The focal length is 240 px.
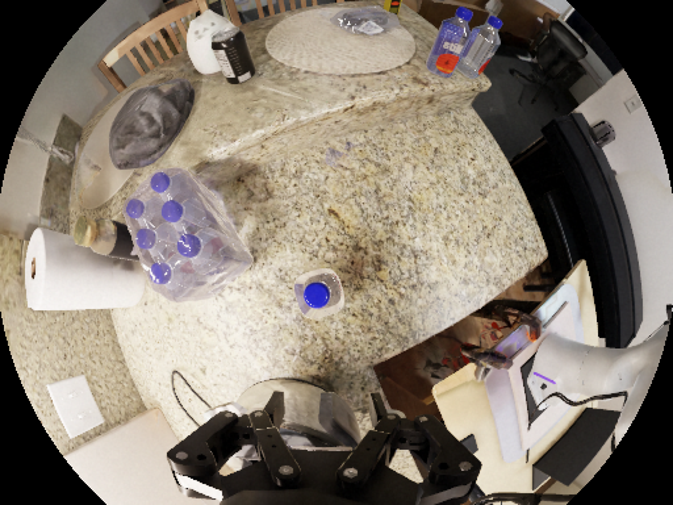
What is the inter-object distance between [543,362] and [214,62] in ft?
3.263

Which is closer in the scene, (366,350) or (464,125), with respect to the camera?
(366,350)

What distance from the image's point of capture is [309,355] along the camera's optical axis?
1.381ft

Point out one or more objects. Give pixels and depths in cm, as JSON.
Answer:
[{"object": "round woven placemat", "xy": [318, 41], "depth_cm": 39.4}, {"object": "black drink can", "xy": [234, 44], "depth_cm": 27.2}]

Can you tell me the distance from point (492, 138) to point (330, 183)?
48.0 cm

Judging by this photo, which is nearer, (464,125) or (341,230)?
(341,230)

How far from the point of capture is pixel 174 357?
41.0 cm

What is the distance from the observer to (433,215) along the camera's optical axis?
46.4 centimetres

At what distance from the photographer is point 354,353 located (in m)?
0.423

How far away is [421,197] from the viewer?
46.8 cm

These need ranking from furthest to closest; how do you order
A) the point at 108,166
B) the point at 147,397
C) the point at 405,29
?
the point at 405,29 → the point at 147,397 → the point at 108,166

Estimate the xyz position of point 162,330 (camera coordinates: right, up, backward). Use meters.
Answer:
(-0.401, -0.180, -0.417)

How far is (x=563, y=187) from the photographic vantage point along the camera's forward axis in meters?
0.887

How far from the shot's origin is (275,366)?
416mm

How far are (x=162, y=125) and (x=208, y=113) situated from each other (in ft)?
0.320

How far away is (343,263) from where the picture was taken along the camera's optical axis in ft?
1.465

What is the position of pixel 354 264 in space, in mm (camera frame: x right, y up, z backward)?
(34, -24, -446)

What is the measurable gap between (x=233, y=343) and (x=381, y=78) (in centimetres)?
62.0
